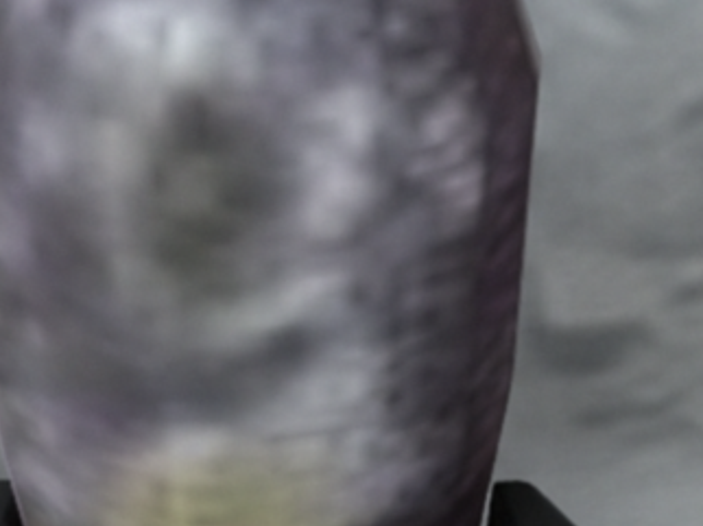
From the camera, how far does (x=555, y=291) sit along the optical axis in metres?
0.139

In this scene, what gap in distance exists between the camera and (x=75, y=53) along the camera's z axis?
0.253 feet

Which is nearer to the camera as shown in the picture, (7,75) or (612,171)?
(7,75)

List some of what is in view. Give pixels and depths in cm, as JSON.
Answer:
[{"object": "purple handled scraper", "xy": [280, 105], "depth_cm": 7.8}]

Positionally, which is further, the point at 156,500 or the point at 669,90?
the point at 669,90

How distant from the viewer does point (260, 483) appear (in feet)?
0.300

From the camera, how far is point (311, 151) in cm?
7.9

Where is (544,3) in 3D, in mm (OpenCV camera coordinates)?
(15, -21, 122)

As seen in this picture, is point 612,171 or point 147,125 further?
point 612,171

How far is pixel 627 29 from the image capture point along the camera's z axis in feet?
0.406

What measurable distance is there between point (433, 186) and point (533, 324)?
0.198 ft

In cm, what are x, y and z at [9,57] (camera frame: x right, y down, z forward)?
(-1.8, -1.1, 7.9)

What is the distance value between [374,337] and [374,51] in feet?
0.058

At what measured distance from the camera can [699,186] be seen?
0.440 ft

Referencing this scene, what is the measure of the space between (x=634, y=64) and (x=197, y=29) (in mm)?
59

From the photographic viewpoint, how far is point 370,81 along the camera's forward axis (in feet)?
0.257

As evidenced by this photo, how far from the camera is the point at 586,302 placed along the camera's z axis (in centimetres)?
14.0
